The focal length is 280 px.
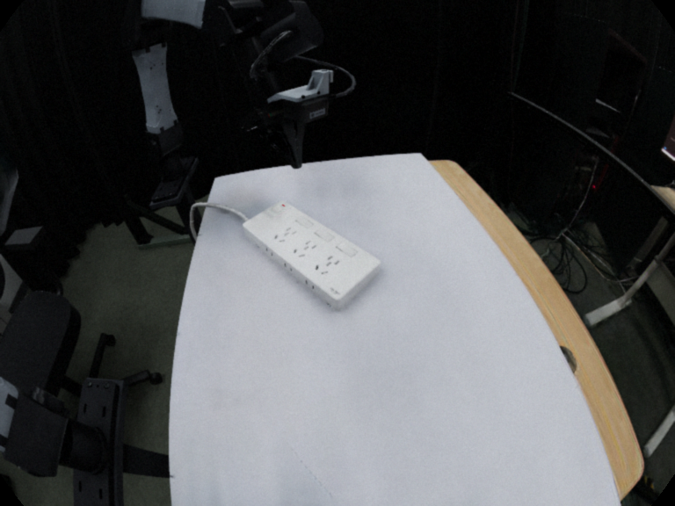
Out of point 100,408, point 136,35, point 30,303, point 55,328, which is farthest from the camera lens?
point 30,303

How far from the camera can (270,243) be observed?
396 millimetres

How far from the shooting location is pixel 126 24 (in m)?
0.274

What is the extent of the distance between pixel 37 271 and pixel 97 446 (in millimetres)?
1732

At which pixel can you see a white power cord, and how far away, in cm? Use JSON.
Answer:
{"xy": [243, 217], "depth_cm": 45.6}

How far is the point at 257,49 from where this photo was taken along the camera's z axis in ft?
0.941

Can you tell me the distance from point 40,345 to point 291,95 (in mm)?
936

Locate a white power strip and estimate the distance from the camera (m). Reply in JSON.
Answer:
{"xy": [297, 254], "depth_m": 0.380}

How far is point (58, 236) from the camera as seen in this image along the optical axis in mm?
1178

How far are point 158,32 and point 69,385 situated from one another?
1.100 metres

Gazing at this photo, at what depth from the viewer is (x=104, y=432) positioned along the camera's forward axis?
200 mm

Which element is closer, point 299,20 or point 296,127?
point 299,20

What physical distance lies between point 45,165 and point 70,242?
56.5cm

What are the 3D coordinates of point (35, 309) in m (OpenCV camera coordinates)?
(-1.013, 0.190, 0.518)

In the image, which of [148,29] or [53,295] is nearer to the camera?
[148,29]

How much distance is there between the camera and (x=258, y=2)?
267mm

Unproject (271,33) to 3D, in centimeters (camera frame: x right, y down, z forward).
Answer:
(-8.1, -26.6, 25.7)

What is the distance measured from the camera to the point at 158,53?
0.361m

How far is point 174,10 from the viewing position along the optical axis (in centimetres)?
25.9
